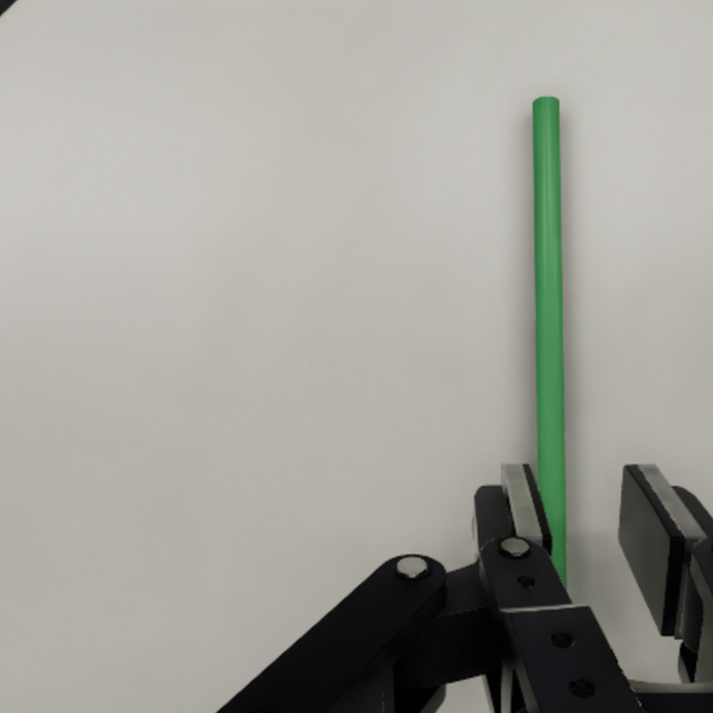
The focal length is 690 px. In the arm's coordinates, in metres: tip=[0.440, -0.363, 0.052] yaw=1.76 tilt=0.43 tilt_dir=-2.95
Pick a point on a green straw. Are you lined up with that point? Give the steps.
Green straw: at (543, 288)
Going straight down, the gripper lands at: (556, 500)
Error right in the image ≈ -0.002 m
Error up in the image ≈ 0.060 m
Image right, in the arm's axes = (cos(yaw), sin(yaw)) = (cos(1.76), sin(1.76)) = (-0.188, 0.982)
Image up, in the arm's axes = (-sin(yaw), cos(yaw)) = (-0.982, -0.188)
Move = error right · image right + error up · image up = -0.002 · (-0.188, 0.982) + 0.060 · (-0.982, -0.188) = (-0.059, -0.013) m
New position = tip + move = (0.440, -0.363) + (-0.059, -0.013) = (0.381, -0.376) m
Distance to move = √((-0.059)² + (-0.013)²) = 0.060 m
Lined up (within 0.02 m)? 0.060 ≥ 0.02, so no
